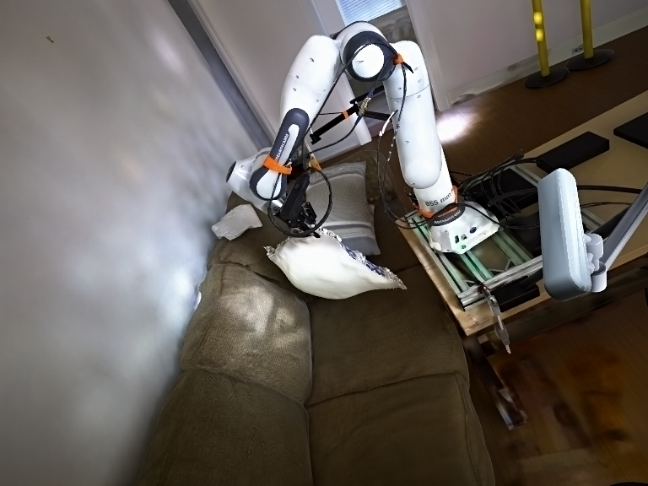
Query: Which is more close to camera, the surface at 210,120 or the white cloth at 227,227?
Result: white cloth at 227,227
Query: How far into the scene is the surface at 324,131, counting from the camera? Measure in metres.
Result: 1.55
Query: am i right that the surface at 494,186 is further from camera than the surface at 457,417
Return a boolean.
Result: True
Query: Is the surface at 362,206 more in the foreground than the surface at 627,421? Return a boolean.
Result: False
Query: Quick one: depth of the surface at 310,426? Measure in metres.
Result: 1.38
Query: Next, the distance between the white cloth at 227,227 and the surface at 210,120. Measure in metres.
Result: 1.09
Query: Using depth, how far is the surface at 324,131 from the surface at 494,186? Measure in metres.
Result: 0.69
